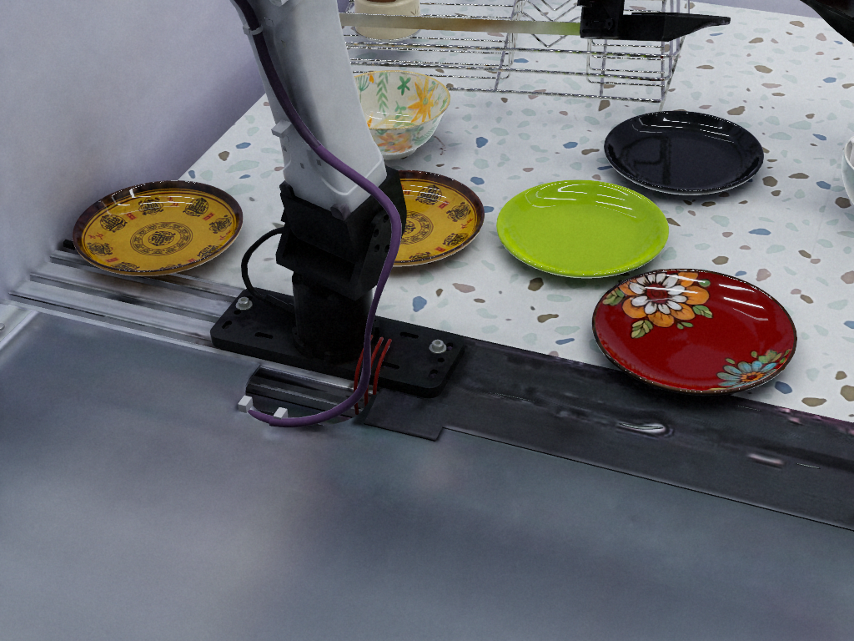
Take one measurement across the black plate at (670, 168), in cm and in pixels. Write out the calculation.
Physical span ≈ 15.1 cm
Opposite edges: (604, 153), (763, 153)
Apparent span = 763 - 604 = 159 px
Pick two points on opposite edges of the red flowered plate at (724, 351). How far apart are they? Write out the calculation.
Physical span ≈ 15.9 cm
Opposite edges: (593, 332), (796, 332)
Apparent span = 796 - 593 = 203 px
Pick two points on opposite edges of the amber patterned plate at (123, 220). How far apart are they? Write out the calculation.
Physical span ≈ 15.1 cm
Opposite edges: (72, 239), (243, 217)
Apparent span = √((243 - 72)² + (239 - 217)²) = 172 px
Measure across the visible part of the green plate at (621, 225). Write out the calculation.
Physical span ≈ 15.1 cm
Opposite edges: (496, 228), (668, 228)
Apparent span = 668 - 496 = 172 px
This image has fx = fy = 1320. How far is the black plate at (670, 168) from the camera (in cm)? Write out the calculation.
Distance = focal length · physical span / apparent span = 1320 · 15.1 / 159 = 125.4 cm
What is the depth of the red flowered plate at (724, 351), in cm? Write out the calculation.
Distance = focal length · physical span / apparent span = 1320 · 15.9 / 203 = 103.4 cm
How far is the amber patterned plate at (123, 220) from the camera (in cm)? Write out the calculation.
Distance = focal length · physical span / apparent span = 1320 · 15.1 / 172 = 115.9 cm
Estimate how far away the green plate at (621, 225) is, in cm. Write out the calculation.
Distance = focal length · physical span / apparent span = 1320 · 15.1 / 172 = 115.9 cm
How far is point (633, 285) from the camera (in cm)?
109.6
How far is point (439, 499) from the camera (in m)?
0.921
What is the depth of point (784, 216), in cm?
120.4
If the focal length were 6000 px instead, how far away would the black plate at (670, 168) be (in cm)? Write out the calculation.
Distance = focal length · physical span / apparent span = 6000 · 15.1 / 159 = 569.8 cm
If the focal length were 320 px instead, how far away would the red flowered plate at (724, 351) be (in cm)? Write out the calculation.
Distance = focal length · physical span / apparent span = 320 · 15.9 / 203 = 25.1 cm
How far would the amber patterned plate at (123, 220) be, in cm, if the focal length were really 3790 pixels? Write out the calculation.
Distance = focal length · physical span / apparent span = 3790 · 15.1 / 172 = 332.7 cm
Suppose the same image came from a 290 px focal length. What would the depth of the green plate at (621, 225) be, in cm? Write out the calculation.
Distance = focal length · physical span / apparent span = 290 · 15.1 / 172 = 25.5 cm
